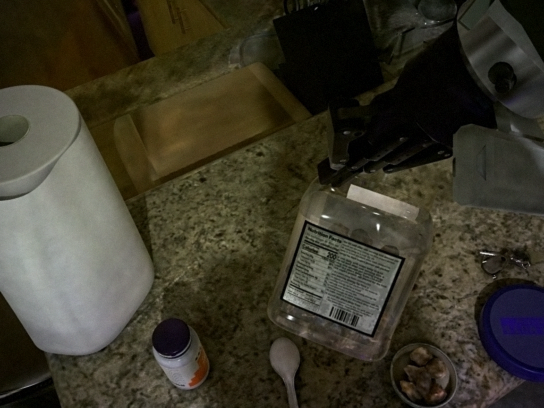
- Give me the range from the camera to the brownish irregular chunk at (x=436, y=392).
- 564 mm
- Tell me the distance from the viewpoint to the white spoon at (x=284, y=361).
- 599 mm
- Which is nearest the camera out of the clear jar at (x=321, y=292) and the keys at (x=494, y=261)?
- The clear jar
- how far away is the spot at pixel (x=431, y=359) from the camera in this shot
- 603 mm
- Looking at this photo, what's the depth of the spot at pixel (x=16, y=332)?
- 991 mm
